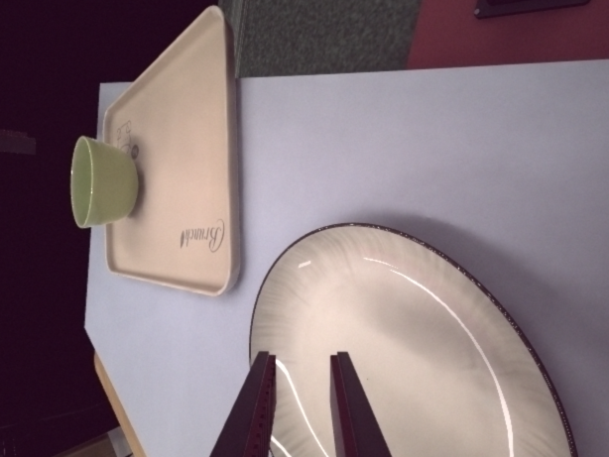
- Find the distance between the beige plastic serving tray near (190, 198) and the camera. Write numbers in words.
- thirty-six centimetres
- Is it the case that pixel (69, 58) lies farther from the camera than pixel (151, 408)? Return a boolean.
- true
- The green ceramic bowl near (111, 184) is it farther from camera than pixel (226, 439)? Return a boolean.
- true
- What's the additional depth of pixel (288, 301) compared with pixel (573, 394)? Write numbers in words.
- ten centimetres
- Depth reading at pixel (69, 167)? Write numbers in words.
- one hundred twenty-seven centimetres
- How far away does pixel (397, 262) sit from the point where this was shot? Write numbers in words.
- seventeen centimetres
